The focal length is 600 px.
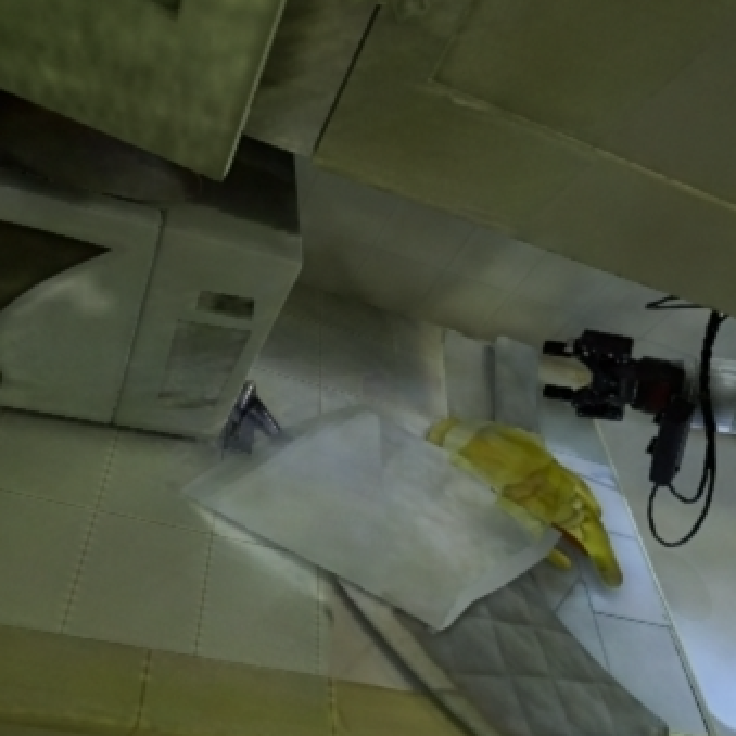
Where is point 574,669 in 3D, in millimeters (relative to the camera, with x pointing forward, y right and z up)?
(626, 190, -288)

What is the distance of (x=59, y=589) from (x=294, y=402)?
32.3 centimetres

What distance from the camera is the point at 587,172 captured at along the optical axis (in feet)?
1.299

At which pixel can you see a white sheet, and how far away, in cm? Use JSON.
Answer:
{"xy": [383, 493], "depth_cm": 66.0}

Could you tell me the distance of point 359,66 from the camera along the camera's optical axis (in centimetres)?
33.2

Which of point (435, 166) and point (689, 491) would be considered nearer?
point (435, 166)

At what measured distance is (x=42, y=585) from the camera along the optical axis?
0.465 metres

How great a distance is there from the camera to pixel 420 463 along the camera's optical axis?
71.2 cm

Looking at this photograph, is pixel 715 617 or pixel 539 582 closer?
pixel 539 582

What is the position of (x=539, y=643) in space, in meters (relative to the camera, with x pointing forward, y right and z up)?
(0.629, 0.159, -0.267)

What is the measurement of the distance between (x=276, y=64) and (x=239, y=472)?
405 millimetres

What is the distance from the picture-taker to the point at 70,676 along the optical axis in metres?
0.431

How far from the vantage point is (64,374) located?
495mm

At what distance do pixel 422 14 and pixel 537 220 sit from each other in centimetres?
15.9

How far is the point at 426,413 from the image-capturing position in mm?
802

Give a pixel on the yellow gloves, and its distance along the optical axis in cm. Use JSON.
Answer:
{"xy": [519, 457], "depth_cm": 75.1}

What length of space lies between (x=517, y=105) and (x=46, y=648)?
1.644 ft

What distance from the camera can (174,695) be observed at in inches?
18.03

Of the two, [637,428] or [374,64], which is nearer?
[374,64]
